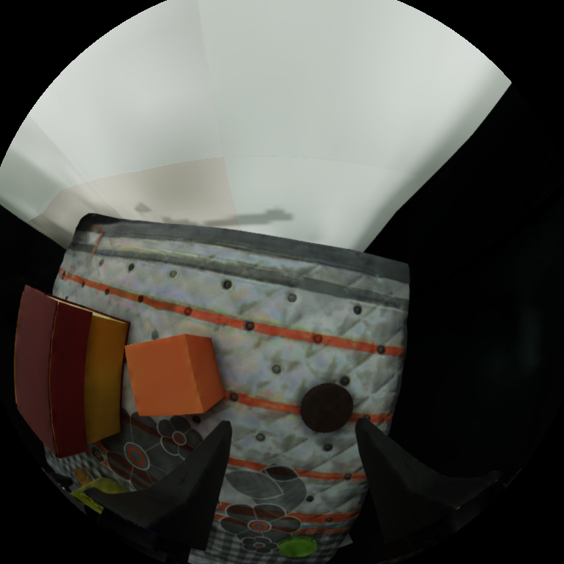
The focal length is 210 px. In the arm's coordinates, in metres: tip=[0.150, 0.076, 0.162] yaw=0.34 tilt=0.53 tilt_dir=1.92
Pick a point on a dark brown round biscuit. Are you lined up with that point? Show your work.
Dark brown round biscuit: at (325, 414)
Going straight down, the gripper lands at: (289, 394)
Error right in the image ≈ 0.031 m
Error up in the image ≈ -0.017 m
Image right, in the arm's axes = (cos(yaw), sin(yaw)) = (cos(0.34), sin(0.34)) = (0.943, 0.333)
Image up, in the arm's axes = (-sin(yaw), cos(yaw)) = (-0.333, 0.943)
Move = error right * image right + error up * image up = 0.031 * (0.943, 0.333) + (-0.017) * (-0.333, 0.943) = (0.035, -0.006) m
New position = tip + move = (0.150, 0.076) + (0.035, -0.006) = (0.185, 0.070) m
Length of the move = sqrt(0.035^2 + (-0.006)^2) = 0.036 m
Lined up (within 0.02 m)? 0.036 >= 0.02, so no
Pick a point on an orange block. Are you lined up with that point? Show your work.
Orange block: at (177, 362)
Going straight down, the gripper lands at: (289, 394)
Error right in the image ≈ -0.078 m
Error up in the image ≈ 0.031 m
Image right, in the arm's axes = (cos(yaw), sin(yaw)) = (cos(0.34), sin(0.34)) = (0.943, 0.333)
Image up, in the arm's axes = (-sin(yaw), cos(yaw)) = (-0.333, 0.943)
Move = error right * image right + error up * image up = -0.078 * (0.943, 0.333) + 0.031 * (-0.333, 0.943) = (-0.084, 0.003) m
New position = tip + move = (0.150, 0.076) + (-0.084, 0.003) = (0.066, 0.079) m
Length of the move = sqrt((-0.084)^2 + 0.003^2) = 0.084 m
Lined up (within 0.02 m)? 0.084 >= 0.02, so no
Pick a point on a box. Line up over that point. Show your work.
Box: at (87, 378)
Going straight down, the gripper lands at: (289, 394)
Error right in the image ≈ -0.184 m
Error up in the image ≈ -0.003 m
Image right, in the arm's axes = (cos(yaw), sin(yaw)) = (cos(0.34), sin(0.34)) = (0.943, 0.333)
Image up, in the arm's axes = (-sin(yaw), cos(yaw)) = (-0.333, 0.943)
Move = error right * image right + error up * image up = -0.184 * (0.943, 0.333) + (-0.003) * (-0.333, 0.943) = (-0.173, -0.064) m
New position = tip + move = (0.150, 0.076) + (-0.173, -0.064) = (-0.023, 0.012) m
Length of the move = sqrt((-0.173)^2 + (-0.064)^2) = 0.184 m
Lined up already (within 0.02 m)? 0.184 >= 0.02, so no
